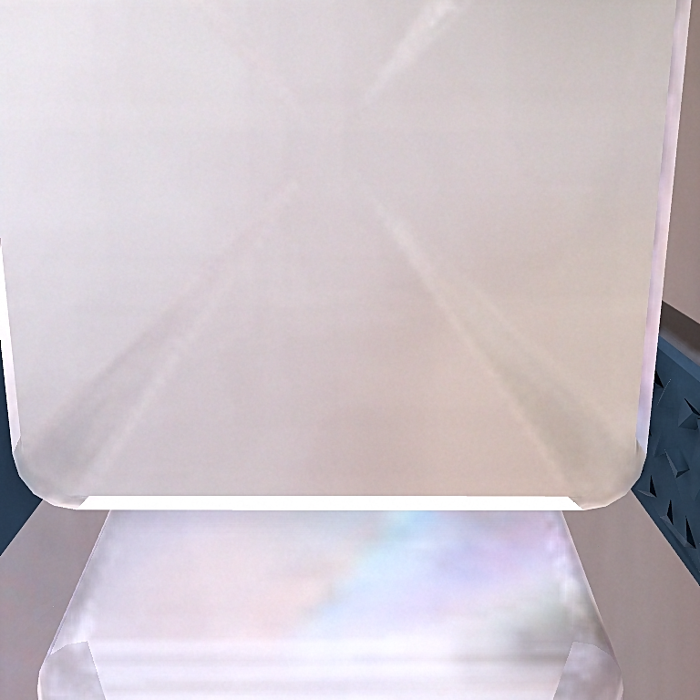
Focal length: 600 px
<question>the depth at pixel (379, 179)?</question>
<answer>It's about 4.4cm away.</answer>
<question>Guess how far pixel (75, 603) is from the lens.</question>
<answer>Estimated at 6.1cm.</answer>
<question>how far away is pixel (596, 598) from the camera in this shot</question>
<answer>Its depth is about 22.5cm.</answer>
